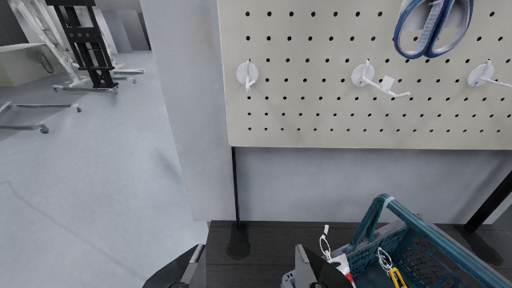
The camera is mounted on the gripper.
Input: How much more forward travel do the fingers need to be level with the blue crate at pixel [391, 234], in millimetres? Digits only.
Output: 233
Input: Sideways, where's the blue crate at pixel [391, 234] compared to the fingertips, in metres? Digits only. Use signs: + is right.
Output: +0.252
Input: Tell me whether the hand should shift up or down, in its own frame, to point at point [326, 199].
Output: down
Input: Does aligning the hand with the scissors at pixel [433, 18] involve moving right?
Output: yes
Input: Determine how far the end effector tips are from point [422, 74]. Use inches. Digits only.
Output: 14.1
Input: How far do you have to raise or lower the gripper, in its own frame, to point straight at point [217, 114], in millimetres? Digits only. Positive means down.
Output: -127
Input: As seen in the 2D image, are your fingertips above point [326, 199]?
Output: no
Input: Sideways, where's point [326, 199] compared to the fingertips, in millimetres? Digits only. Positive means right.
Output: +175
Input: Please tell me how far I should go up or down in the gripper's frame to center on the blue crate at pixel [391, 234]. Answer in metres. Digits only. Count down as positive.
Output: +0.092
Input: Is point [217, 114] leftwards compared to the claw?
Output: yes
